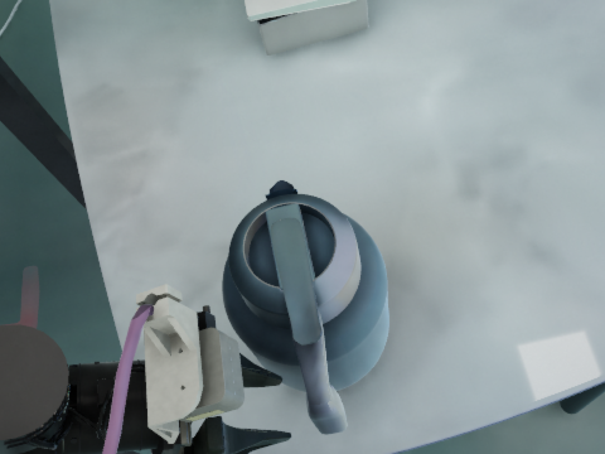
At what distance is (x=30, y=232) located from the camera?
5.406 feet

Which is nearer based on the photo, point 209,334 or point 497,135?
point 209,334

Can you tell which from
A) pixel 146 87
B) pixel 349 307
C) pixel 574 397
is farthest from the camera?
pixel 574 397

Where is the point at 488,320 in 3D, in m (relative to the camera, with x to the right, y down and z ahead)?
(0.186, 0.094, 0.657)

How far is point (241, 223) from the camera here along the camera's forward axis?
0.501 meters

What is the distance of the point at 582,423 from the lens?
1292 millimetres

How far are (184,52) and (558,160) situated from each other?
48.2 centimetres

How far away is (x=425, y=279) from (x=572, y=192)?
0.613ft

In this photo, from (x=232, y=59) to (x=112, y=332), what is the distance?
876mm

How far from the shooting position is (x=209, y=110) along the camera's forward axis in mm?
813

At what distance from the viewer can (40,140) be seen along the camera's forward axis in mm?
1138

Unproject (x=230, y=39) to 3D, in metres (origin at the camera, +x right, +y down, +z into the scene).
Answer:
(-0.094, -0.244, 0.857)

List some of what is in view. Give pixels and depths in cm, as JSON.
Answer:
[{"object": "blue-grey container", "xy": [338, 357], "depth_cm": 52.1}]

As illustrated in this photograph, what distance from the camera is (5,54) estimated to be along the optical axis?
1910mm

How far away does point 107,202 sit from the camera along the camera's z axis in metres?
0.776

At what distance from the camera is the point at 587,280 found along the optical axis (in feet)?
2.167

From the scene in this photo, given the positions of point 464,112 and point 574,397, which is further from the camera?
point 574,397

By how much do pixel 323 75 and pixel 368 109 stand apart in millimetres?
77
